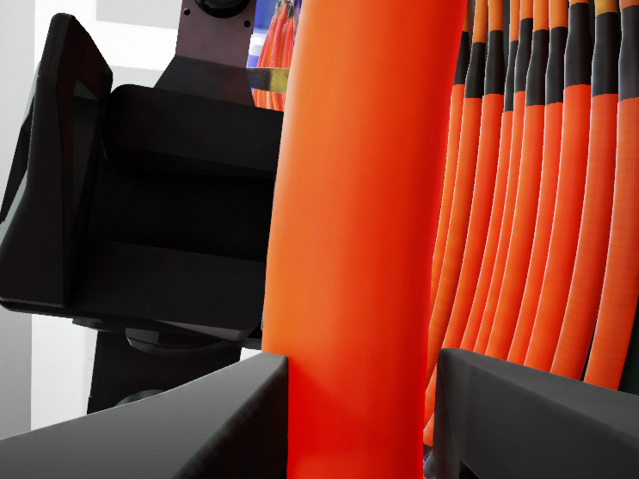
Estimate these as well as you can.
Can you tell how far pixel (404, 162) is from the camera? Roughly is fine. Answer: Approximately 7 centimeters
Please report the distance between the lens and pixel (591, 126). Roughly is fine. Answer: Approximately 41 centimeters
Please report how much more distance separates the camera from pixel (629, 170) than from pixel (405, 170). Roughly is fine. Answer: Approximately 31 centimeters
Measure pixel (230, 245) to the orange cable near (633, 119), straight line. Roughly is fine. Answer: Approximately 27 centimeters
